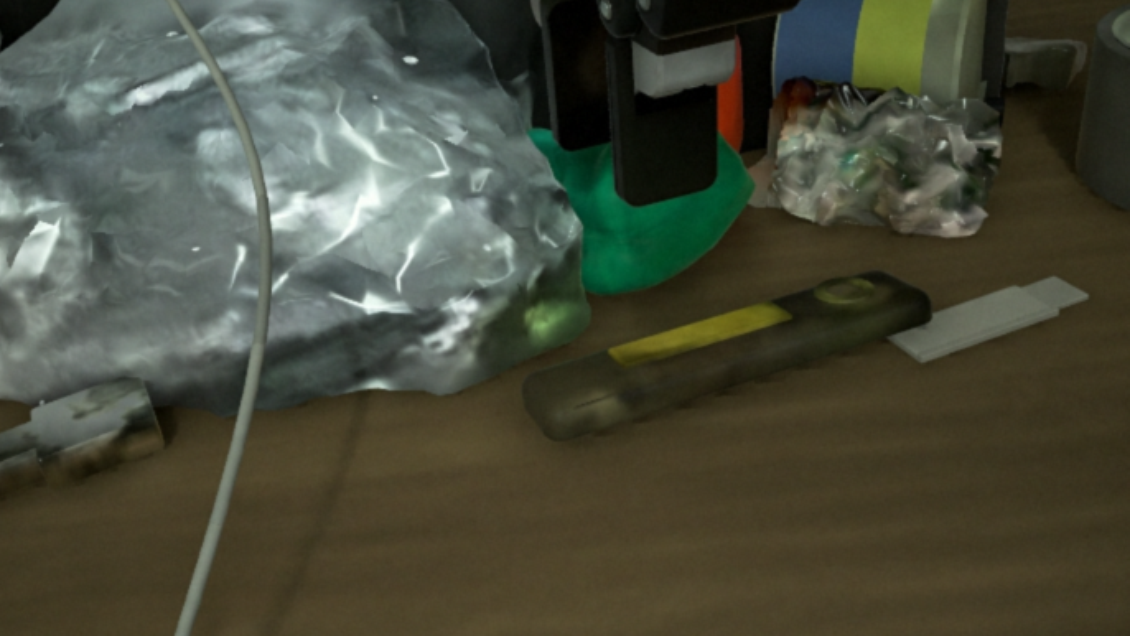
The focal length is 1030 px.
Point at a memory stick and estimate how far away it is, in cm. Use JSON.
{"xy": [1023, 313], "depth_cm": 27.4}
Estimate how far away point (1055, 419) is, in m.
0.241
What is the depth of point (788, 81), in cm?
35.9
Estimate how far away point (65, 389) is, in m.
0.291
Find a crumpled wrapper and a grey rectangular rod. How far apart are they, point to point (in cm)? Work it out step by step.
Crumpled wrapper: at (854, 157), depth ≈ 32.8 cm
Grey rectangular rod: at (119, 409), depth ≈ 27.2 cm
Gap in the image plane ≈ 22.5 cm
Depth gap = 32.8 - 27.2 = 5.6 cm
Total distance = √(gap in the image plane² + depth gap²) = √(22.5² + 5.6²) = 23.2 cm
